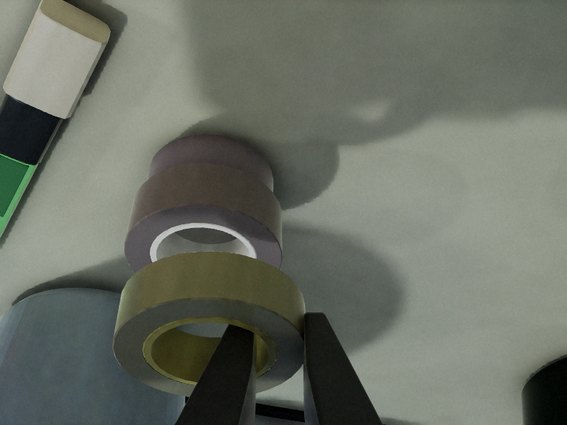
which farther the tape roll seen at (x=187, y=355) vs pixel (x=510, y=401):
pixel (x=510, y=401)
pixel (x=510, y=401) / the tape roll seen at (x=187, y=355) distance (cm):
21.3
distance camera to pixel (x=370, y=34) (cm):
15.2
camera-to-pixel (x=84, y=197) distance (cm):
19.3
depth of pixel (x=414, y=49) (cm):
15.5
